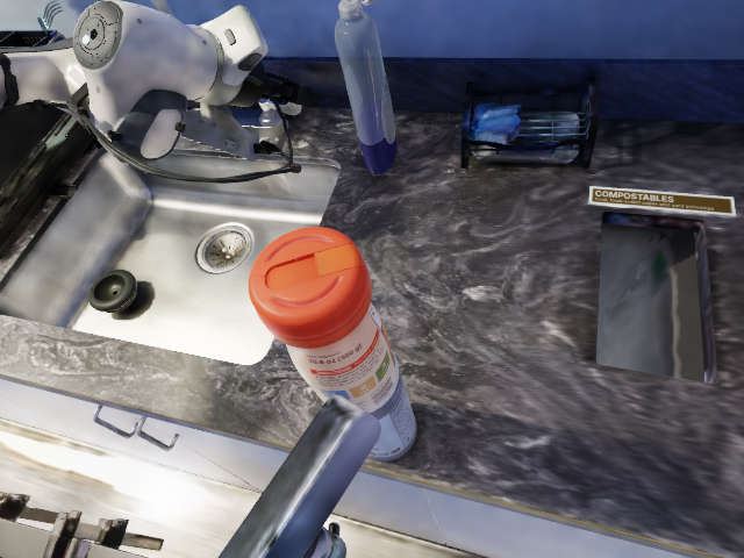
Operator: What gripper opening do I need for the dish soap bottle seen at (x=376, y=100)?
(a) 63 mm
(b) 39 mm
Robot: (a)
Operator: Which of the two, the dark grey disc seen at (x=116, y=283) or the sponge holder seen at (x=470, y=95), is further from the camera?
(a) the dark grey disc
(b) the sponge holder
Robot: (a)
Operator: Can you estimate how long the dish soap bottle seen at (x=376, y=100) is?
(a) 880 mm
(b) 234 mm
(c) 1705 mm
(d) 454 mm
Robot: (b)
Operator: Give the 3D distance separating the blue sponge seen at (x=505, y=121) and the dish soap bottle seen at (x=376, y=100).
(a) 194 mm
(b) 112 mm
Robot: (a)
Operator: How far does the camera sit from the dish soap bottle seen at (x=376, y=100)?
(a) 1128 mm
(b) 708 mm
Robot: (b)
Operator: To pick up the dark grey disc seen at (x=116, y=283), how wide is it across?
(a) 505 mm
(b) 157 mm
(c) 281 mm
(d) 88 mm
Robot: (d)
